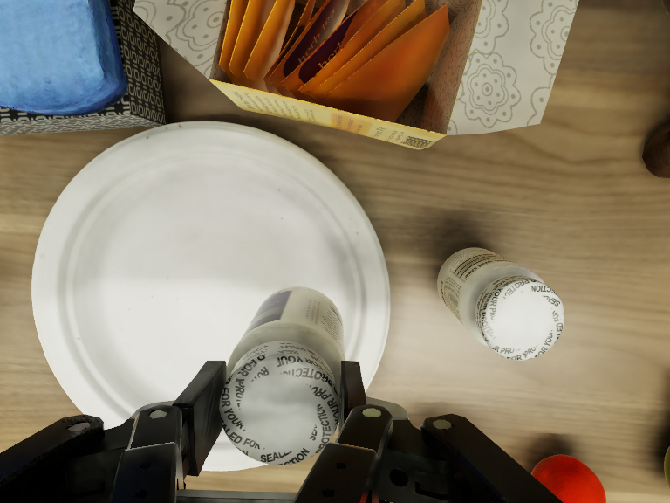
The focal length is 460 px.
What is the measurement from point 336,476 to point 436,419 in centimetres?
3.9

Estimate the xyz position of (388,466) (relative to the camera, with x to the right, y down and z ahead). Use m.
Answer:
(0.014, 0.055, 0.117)

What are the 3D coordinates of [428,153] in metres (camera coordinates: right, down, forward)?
(0.058, -0.061, 0.286)

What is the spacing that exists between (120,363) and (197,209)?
0.116 m

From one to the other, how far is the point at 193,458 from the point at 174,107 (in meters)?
0.216

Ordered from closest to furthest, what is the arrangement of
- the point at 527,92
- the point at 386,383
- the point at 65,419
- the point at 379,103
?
the point at 65,419
the point at 527,92
the point at 379,103
the point at 386,383

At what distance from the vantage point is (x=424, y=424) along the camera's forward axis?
11.7 centimetres

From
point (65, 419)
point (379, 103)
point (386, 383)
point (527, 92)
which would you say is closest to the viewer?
point (65, 419)

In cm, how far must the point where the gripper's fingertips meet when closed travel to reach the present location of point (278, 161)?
13.9

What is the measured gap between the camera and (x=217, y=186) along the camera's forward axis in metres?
0.287

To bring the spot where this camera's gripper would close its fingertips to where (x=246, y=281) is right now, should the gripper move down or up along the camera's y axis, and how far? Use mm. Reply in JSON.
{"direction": "up", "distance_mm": 30}

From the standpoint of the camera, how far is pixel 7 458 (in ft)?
0.338

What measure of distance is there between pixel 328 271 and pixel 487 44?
0.515ft

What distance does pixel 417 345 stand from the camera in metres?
0.305

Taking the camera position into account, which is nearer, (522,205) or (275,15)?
(275,15)

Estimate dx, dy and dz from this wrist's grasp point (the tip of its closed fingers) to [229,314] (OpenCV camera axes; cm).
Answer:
(-5.0, -0.8, 12.9)

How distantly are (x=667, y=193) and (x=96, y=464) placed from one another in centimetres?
33.5

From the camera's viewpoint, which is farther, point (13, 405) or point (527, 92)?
point (13, 405)

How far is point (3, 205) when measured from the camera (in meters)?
0.289

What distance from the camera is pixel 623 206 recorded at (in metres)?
0.292

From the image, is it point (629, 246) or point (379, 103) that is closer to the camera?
point (379, 103)

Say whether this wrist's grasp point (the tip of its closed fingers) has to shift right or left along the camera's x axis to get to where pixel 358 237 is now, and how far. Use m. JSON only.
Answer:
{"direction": "right", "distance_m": 0.033}

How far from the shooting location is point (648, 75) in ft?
0.918

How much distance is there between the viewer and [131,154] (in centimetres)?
26.4

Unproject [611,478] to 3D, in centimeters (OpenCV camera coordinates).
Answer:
(19.3, 15.9, 32.1)

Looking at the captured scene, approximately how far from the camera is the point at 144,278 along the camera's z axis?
0.296m

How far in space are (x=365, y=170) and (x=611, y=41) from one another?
166mm
